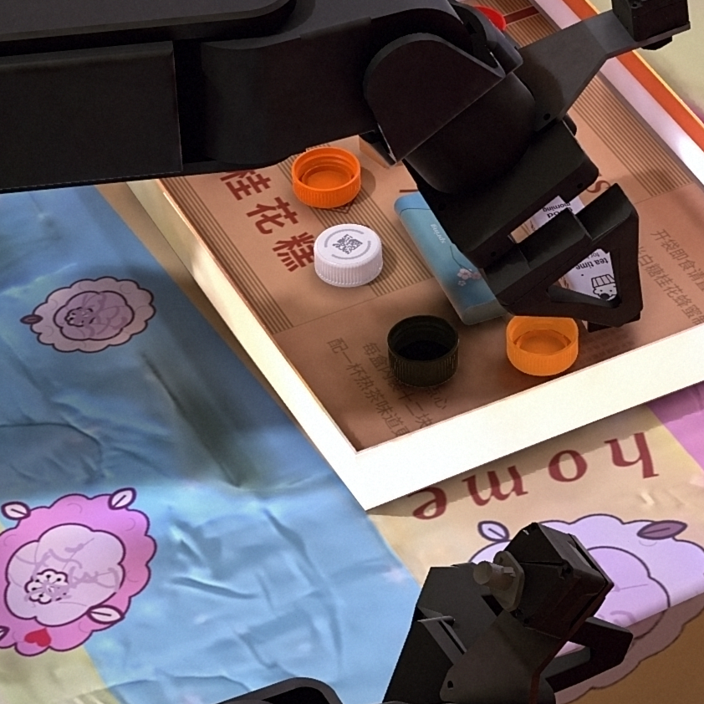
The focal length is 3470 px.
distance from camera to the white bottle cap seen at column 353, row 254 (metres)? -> 1.52 meters.
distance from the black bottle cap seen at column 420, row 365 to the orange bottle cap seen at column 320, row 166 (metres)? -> 0.15 meters.
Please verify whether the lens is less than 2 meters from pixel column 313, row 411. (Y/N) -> Y.
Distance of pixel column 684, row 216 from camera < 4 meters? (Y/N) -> Y.
